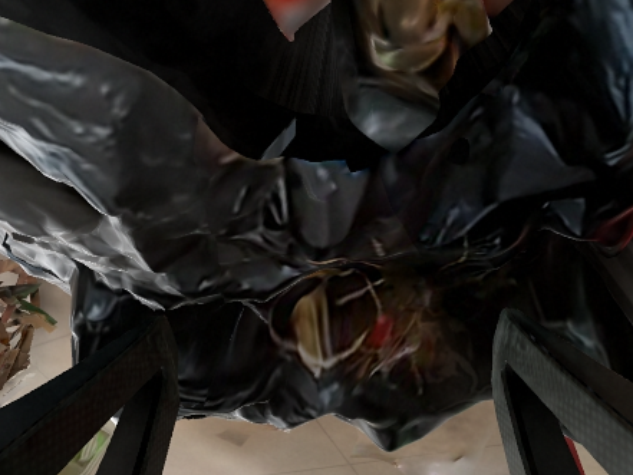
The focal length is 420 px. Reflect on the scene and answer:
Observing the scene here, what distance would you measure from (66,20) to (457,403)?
381mm

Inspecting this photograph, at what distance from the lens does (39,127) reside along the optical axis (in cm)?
17.7

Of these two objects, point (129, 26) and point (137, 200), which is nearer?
point (137, 200)

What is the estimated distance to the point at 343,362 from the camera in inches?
12.09

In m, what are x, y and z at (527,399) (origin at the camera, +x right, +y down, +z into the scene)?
(0.046, 0.035, 0.087)

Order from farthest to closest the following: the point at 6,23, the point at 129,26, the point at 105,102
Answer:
the point at 129,26
the point at 105,102
the point at 6,23

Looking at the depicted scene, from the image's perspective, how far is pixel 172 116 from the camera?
19.4cm

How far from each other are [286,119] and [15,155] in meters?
0.22

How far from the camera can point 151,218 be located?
21.2cm

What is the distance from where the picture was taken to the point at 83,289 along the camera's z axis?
0.28 meters

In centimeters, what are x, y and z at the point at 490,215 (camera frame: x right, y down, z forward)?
(11.5, -1.4, 27.3)

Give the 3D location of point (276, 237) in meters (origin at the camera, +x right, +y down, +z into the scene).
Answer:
(-0.023, 0.001, 0.253)

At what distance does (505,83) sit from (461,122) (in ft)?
0.10

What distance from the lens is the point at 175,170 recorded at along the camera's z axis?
207 mm

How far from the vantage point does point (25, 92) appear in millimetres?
169

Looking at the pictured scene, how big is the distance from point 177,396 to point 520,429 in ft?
0.26

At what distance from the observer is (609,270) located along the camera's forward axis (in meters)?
0.30

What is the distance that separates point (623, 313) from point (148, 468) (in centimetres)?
32.7

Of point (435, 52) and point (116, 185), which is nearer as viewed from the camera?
point (116, 185)

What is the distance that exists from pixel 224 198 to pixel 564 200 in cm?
21.3

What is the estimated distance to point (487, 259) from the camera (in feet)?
0.95

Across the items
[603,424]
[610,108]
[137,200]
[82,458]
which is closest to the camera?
[603,424]

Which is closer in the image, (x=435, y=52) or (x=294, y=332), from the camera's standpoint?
(x=435, y=52)
